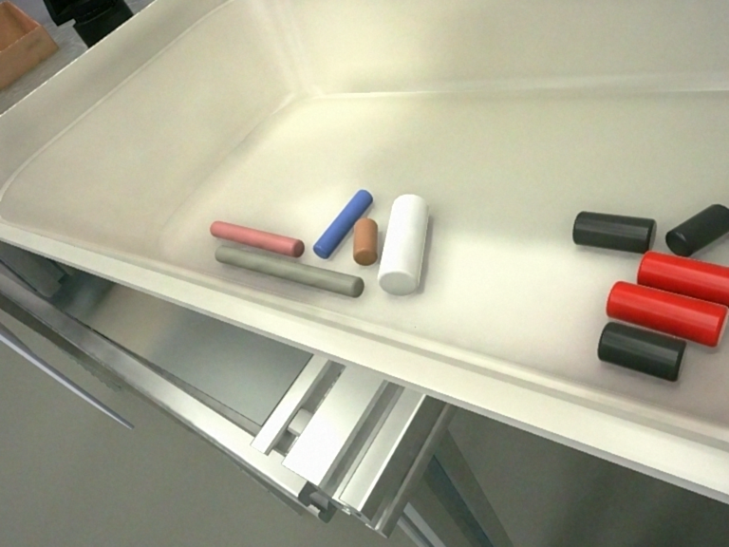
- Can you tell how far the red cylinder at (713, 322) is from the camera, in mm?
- The red cylinder at (713, 322) sits about 164 mm away.
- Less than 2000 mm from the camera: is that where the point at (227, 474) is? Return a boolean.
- true
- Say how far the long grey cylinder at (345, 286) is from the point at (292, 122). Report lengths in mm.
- The distance is about 189 mm.
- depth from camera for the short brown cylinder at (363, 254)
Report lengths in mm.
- That's 248 mm.
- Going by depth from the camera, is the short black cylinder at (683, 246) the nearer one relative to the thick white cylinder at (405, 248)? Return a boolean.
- true
